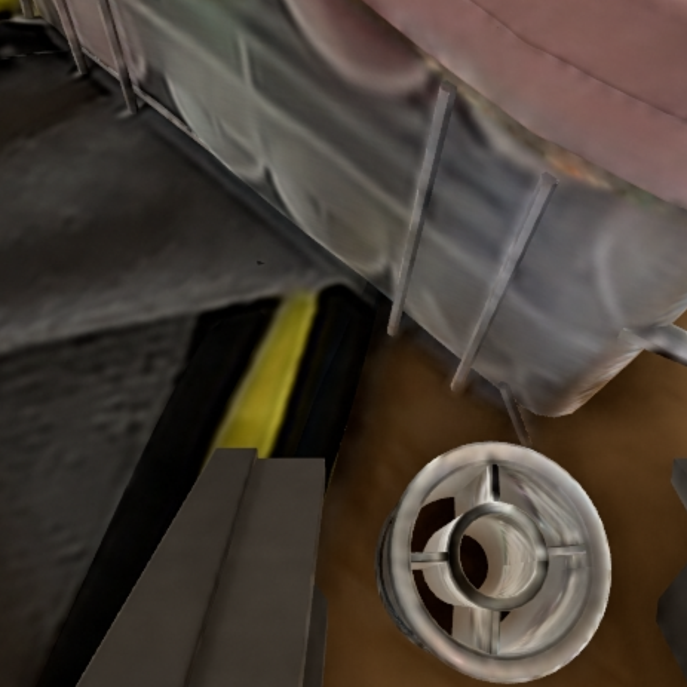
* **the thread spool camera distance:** 8.3 cm
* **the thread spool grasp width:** 2.4 cm
